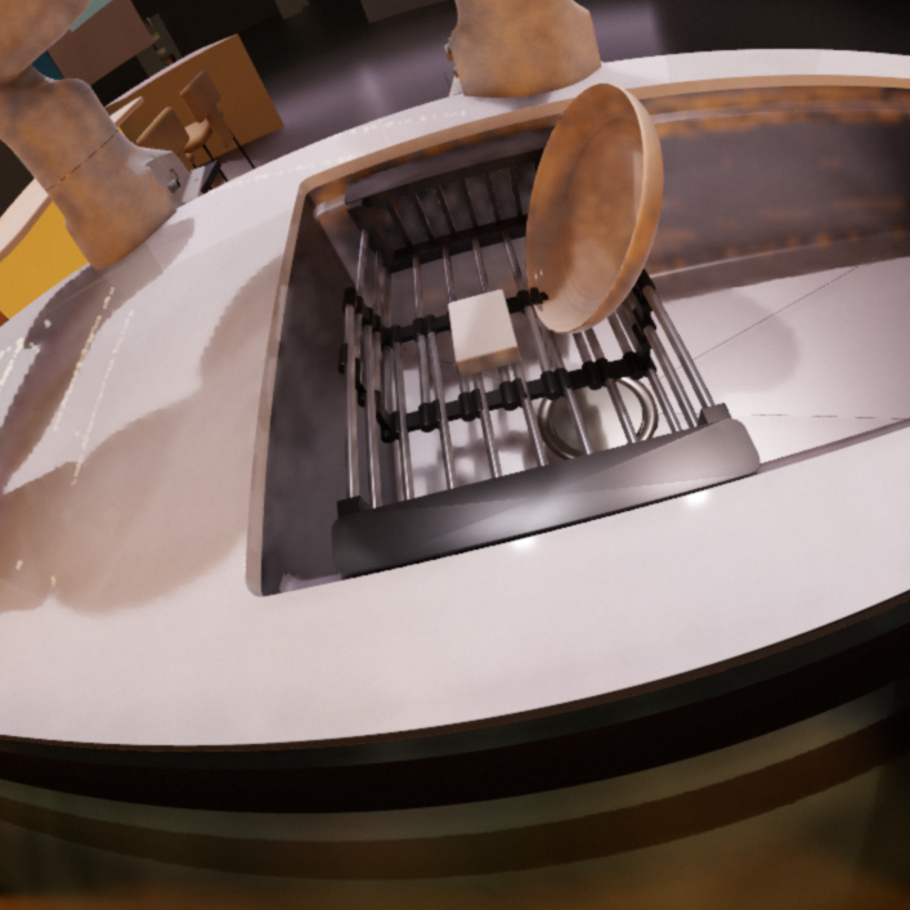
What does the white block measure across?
About 0.045m.

